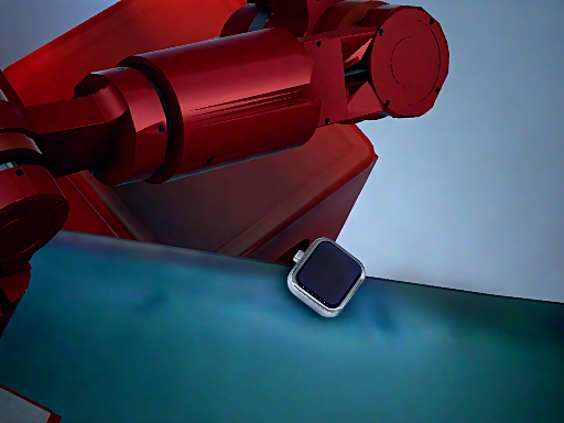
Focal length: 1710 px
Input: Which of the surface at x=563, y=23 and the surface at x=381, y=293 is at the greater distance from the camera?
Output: surface at x=563, y=23
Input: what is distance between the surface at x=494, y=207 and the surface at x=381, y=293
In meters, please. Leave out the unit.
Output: 1.08
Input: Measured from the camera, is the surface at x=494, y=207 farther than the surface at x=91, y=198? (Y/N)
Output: Y
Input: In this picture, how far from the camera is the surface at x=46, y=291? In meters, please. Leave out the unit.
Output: 1.10
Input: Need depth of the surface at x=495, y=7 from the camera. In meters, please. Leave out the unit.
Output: 2.40
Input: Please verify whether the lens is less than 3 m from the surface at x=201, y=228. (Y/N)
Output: Y
